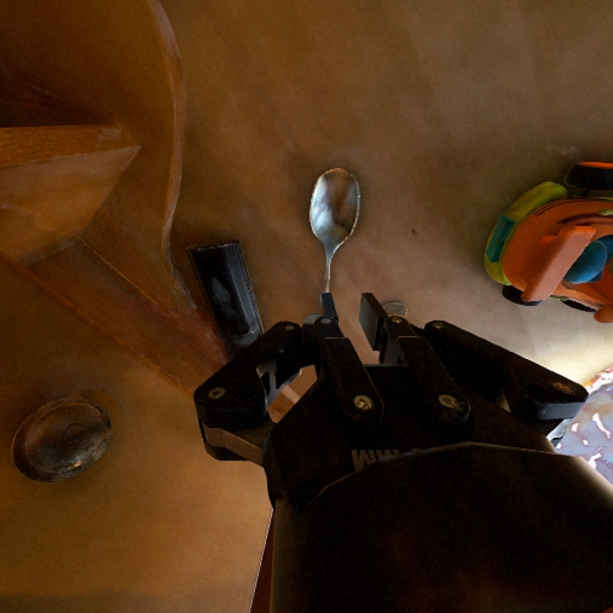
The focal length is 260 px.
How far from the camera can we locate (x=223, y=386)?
8.7cm

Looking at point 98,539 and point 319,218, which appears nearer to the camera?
point 98,539

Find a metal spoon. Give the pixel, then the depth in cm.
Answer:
(333,213), 21.4 cm

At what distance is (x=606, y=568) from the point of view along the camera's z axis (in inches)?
1.16

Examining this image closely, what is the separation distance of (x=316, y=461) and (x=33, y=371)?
0.318 ft

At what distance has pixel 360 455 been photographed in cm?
6.8

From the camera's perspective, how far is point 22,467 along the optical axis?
0.219ft

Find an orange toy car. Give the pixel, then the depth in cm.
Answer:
(543, 227), 15.6 cm

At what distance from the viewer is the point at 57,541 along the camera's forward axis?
0.075 metres

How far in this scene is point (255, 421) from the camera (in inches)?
3.26

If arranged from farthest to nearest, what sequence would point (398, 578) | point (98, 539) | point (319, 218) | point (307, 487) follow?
point (319, 218)
point (98, 539)
point (307, 487)
point (398, 578)

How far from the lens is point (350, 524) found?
0.040 m

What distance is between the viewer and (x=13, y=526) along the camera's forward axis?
7.0 centimetres

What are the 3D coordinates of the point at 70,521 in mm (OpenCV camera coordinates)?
(-71, 65, 78)

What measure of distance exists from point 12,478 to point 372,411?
0.104 meters

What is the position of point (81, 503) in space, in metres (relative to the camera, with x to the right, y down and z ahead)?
(-0.071, 0.062, 0.082)

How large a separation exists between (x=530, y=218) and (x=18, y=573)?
0.269 metres

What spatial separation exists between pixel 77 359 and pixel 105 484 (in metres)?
0.045

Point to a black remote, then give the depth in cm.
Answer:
[242,327], 27.0 cm

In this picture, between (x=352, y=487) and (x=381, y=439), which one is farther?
(x=381, y=439)
